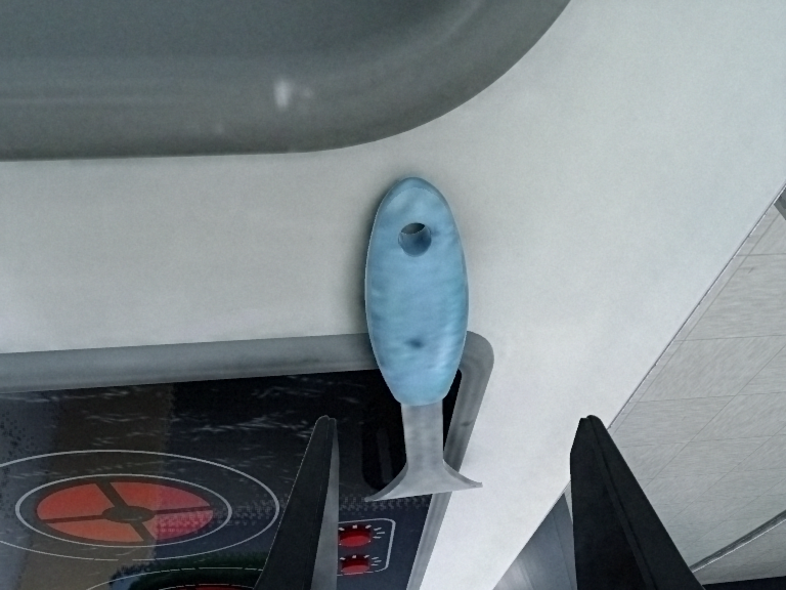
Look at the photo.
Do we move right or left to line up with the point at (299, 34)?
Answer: left
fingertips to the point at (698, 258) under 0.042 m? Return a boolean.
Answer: false
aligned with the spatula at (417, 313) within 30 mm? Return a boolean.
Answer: true
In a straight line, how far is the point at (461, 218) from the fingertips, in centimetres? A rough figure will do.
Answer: 4 cm
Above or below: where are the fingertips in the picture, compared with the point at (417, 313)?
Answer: below
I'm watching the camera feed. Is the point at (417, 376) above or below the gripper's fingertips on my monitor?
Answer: above
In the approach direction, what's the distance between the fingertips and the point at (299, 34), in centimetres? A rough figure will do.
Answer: 2 cm
